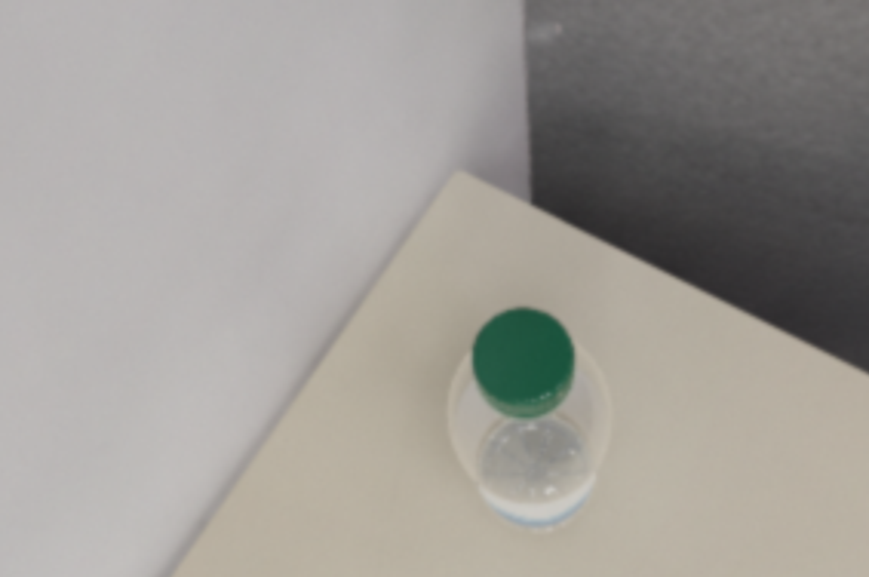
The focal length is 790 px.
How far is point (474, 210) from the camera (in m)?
0.50
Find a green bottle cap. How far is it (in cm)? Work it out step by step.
Location: (535, 382)
Edge pixels: (522, 307), (522, 419)
Span in pixels = 419 - 307 = 112 px
Real span ~ 3.3 cm
Distance = focal length * real span / span in pixels = 790 * 3.3 / 112 = 23.3 cm
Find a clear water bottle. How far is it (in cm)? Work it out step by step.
Location: (569, 452)
Edge pixels: (455, 446), (610, 432)
Span in pixels = sqrt((610 - 455)**2 + (446 - 432)**2) = 156 px
Real span ~ 5.5 cm
Distance = focal length * real span / span in pixels = 790 * 5.5 / 156 = 27.9 cm
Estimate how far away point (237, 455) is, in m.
0.44
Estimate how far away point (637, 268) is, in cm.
47.9
